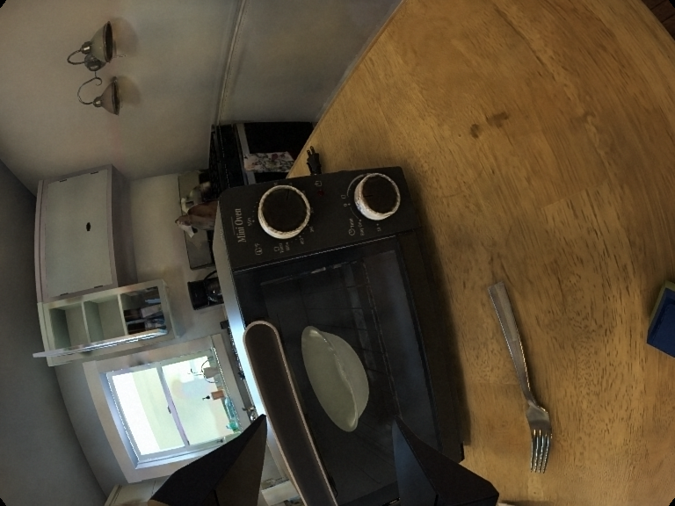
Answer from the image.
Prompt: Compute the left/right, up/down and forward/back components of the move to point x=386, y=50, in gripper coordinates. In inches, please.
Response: Using the gripper's own axes, the move from the fingertips to point x=386, y=50 is 2.5 in right, 14.1 in up and 4.7 in forward.

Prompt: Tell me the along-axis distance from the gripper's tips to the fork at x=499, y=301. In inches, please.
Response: Approximately 3.5 in.

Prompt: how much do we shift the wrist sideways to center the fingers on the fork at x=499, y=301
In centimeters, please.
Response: 15.4 cm right to line up with the fork at x=499, y=301.

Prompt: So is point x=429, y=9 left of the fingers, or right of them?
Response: Looks like right.

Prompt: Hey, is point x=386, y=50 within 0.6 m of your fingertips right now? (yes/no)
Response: yes

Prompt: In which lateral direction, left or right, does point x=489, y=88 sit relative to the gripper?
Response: Easy: right.

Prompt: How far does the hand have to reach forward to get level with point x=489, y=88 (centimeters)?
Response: 3.7 cm along the approach axis.

